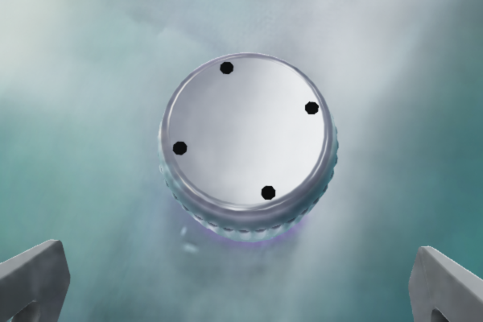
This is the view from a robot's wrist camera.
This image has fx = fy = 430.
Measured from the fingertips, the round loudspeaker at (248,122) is 4.1 centimetres away.
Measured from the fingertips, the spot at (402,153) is 11.2 centimetres away.
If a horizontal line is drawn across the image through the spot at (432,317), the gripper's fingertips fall above it.
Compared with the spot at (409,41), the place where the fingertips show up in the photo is lower.
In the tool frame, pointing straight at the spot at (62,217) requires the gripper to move down.
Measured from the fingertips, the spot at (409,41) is 15.0 centimetres away.
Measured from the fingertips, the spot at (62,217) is 10.9 centimetres away.
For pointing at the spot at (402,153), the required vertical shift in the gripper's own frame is down.
